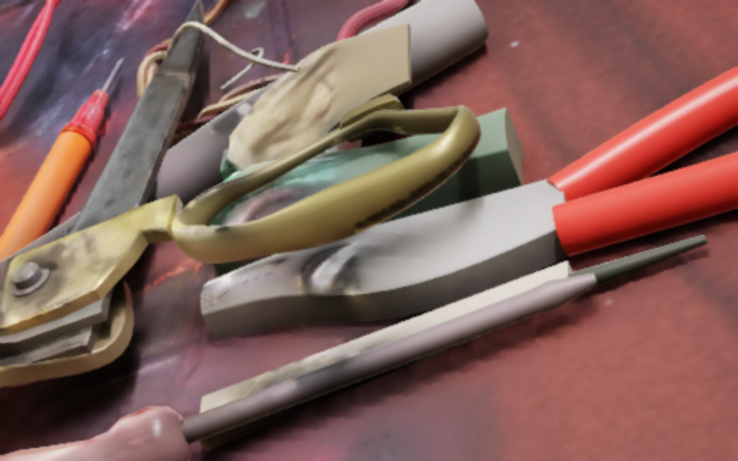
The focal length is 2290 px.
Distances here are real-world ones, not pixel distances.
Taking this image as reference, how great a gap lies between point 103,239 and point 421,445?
0.329 feet

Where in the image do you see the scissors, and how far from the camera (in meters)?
(42, 298), 0.523 meters

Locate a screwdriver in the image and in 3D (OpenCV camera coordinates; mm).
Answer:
[149, 425], at (-47, 42, 492)

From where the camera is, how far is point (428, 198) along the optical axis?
21.05 inches

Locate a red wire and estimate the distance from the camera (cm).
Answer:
(48, 18), 65.2 cm

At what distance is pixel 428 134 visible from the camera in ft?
1.768

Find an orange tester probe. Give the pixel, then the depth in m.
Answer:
[68,146], 0.612 m

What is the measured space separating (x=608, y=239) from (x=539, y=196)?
2.0 centimetres

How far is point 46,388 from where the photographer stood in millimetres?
547

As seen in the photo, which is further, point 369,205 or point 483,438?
point 369,205

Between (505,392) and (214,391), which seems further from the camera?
(214,391)

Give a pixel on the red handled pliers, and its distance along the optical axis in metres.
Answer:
[522,231], 0.505 metres

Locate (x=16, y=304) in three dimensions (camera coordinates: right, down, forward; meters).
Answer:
(-0.081, 0.017, 0.526)

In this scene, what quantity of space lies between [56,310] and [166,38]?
15.8 centimetres

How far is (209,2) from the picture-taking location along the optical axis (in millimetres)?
665

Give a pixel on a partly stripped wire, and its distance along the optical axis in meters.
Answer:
(215, 9), 0.654 meters

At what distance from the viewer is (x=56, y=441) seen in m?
0.529

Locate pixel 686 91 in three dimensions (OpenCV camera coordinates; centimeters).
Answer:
(7.5, -3.3, 54.1)

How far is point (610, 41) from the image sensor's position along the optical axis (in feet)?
1.869

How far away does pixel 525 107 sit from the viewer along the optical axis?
561mm

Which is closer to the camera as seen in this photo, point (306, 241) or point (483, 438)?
point (483, 438)

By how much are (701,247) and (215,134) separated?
5.45 inches

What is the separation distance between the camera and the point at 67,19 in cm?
69.1
